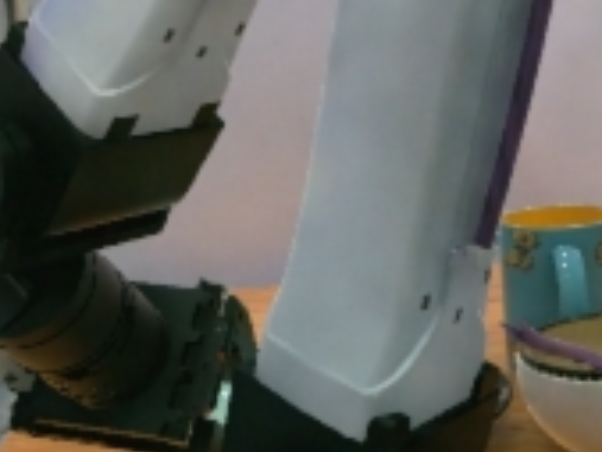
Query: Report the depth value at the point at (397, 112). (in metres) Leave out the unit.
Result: 0.315
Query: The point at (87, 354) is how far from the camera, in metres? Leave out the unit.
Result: 0.494
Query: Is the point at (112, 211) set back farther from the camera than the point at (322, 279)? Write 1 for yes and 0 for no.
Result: 1
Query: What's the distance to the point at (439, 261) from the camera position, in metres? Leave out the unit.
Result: 0.328
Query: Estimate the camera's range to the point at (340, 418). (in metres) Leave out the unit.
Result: 0.343
